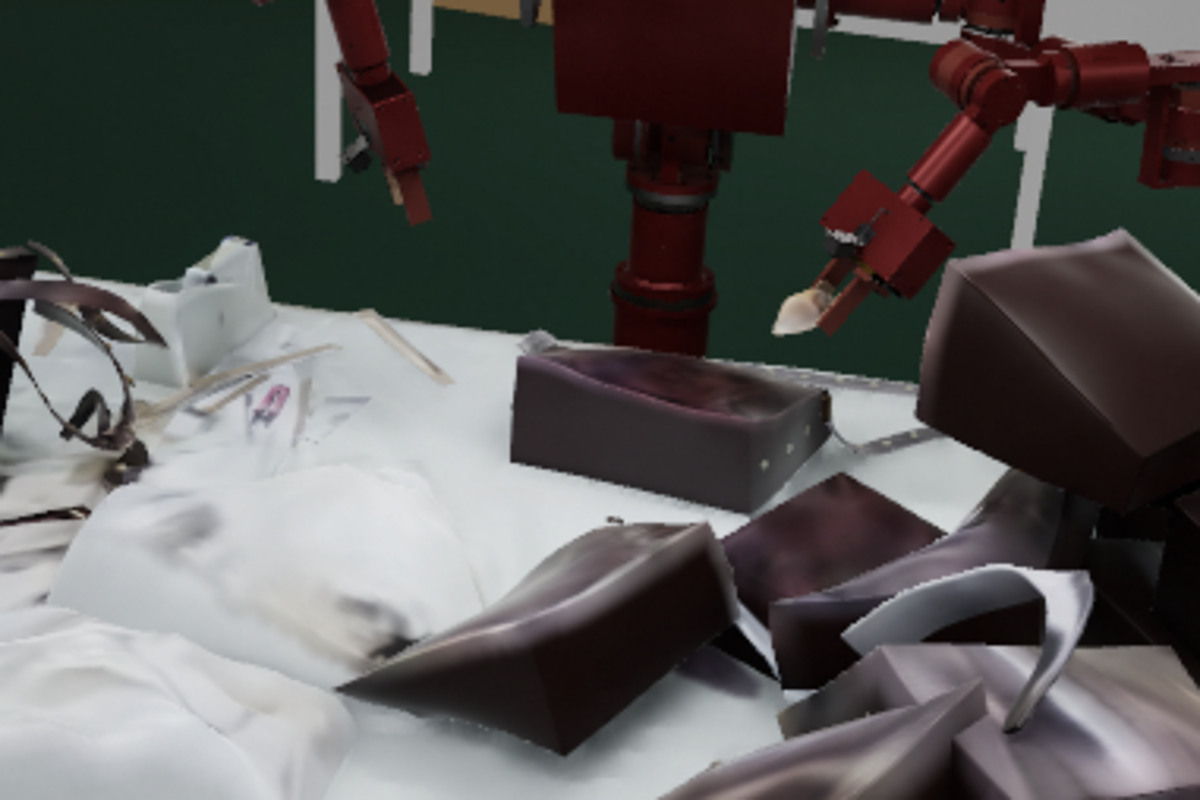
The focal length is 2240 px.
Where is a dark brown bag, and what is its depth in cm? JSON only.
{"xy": [603, 640], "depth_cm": 187.4}
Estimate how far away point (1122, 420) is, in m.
1.851
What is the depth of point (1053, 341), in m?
1.885
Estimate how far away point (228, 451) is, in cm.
233.1
